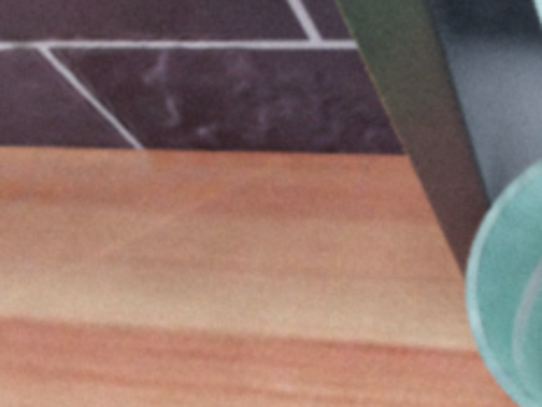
camera proximity pixel (x=238, y=12) vs pixel (x=161, y=145):
pixel (x=238, y=12)
lens-to-pixel (x=301, y=122) distance:
22.6 cm
depth at pixel (x=252, y=194):
24.1 cm
sensor-to-pixel (x=338, y=168) distance:
23.5 cm
